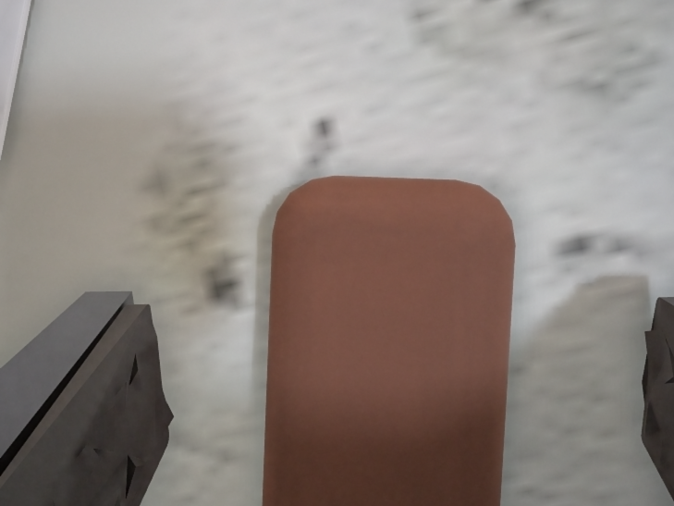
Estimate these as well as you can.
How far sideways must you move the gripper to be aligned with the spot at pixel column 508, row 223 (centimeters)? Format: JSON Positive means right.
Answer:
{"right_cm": 1.0}
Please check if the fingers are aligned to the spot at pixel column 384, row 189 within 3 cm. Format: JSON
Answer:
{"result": true}
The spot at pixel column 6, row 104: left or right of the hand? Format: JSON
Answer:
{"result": "left"}
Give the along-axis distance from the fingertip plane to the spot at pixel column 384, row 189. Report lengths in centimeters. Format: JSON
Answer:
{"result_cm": 0.7}
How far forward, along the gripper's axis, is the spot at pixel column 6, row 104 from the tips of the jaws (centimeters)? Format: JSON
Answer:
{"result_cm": 2.5}
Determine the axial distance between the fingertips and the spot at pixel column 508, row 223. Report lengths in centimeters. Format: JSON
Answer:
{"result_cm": 0.5}
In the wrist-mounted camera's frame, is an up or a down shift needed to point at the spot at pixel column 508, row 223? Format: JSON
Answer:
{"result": "up"}
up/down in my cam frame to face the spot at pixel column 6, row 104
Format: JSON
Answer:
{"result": "up"}
